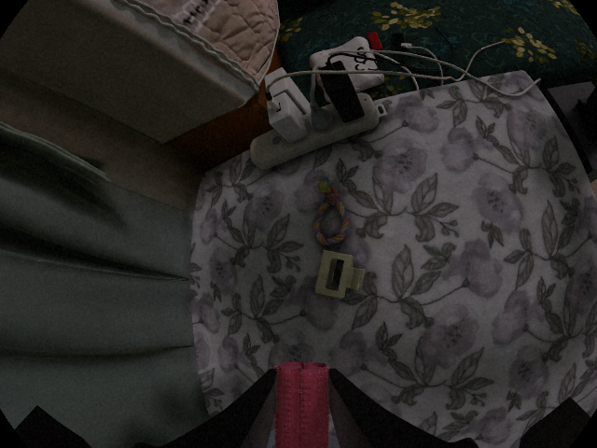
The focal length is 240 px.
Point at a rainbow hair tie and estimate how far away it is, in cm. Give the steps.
Location: (324, 188)
Opposite edges: (328, 246), (335, 188)
Size in pixels = √((335 - 328)² + (246 - 188)²) = 58 px
True size ≈ 7.0 cm
Distance from the camera = focal length · true size / size in pixels = 240 · 7.0 / 58 = 29.0 cm
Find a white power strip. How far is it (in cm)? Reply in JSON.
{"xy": [288, 123], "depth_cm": 28.1}
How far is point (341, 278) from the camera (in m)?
0.260
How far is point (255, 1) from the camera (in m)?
0.272
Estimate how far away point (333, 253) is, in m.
0.265
